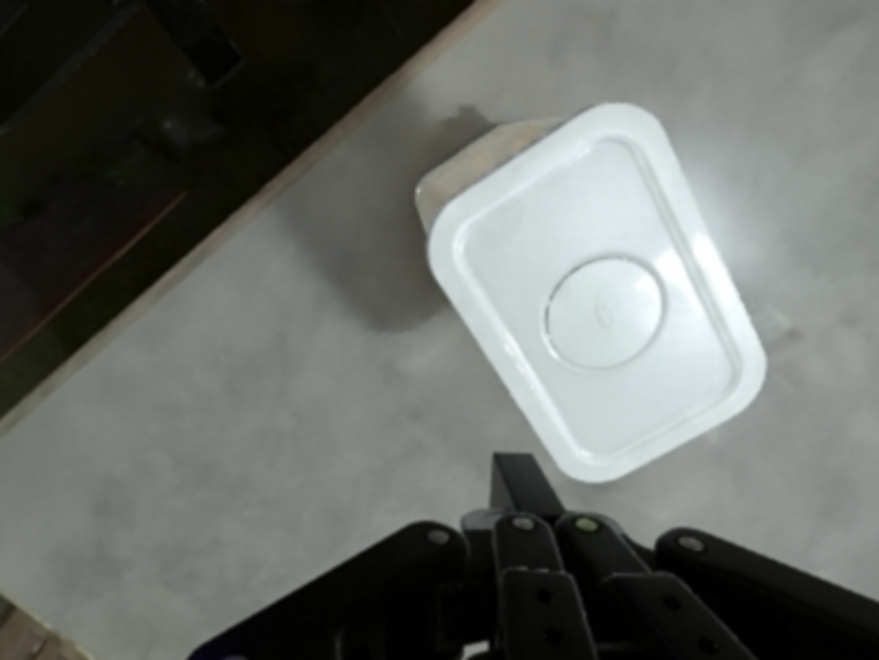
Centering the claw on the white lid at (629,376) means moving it 2.9 in right and 0.1 in up.
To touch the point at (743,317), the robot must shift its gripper 4.7 in right, 1.2 in up and 4.1 in forward.
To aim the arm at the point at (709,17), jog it 6.1 in right and 7.7 in up.
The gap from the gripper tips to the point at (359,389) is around 11.0 in.
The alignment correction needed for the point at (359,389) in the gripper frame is 2.5 in left and 2.1 in down.
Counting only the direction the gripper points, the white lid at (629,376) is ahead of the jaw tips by 4.2 in.
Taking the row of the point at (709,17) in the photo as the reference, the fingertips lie below it.
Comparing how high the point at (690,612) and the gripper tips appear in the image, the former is lower.
